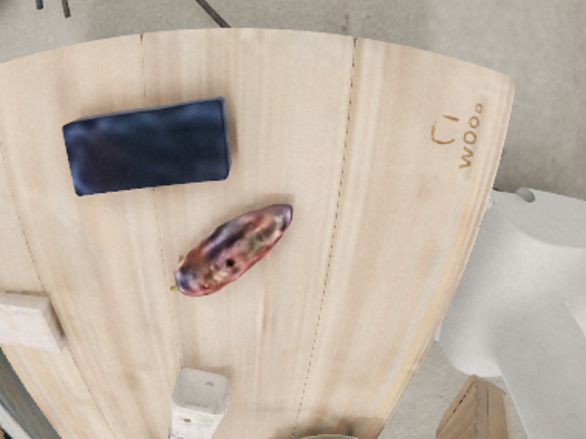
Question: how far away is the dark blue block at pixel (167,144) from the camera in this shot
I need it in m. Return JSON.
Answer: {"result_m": 0.230}

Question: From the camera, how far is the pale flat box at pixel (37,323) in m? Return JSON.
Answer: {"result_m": 0.308}

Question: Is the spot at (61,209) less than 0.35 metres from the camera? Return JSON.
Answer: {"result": true}

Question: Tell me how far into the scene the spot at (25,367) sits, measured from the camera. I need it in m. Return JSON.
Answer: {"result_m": 0.379}

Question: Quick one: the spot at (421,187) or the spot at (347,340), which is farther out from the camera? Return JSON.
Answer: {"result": "spot at (347,340)"}

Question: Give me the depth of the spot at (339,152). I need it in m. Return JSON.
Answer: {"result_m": 0.272}

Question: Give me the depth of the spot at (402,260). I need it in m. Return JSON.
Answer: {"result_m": 0.320}

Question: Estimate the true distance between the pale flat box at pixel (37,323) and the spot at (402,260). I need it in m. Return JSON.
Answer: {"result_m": 0.402}

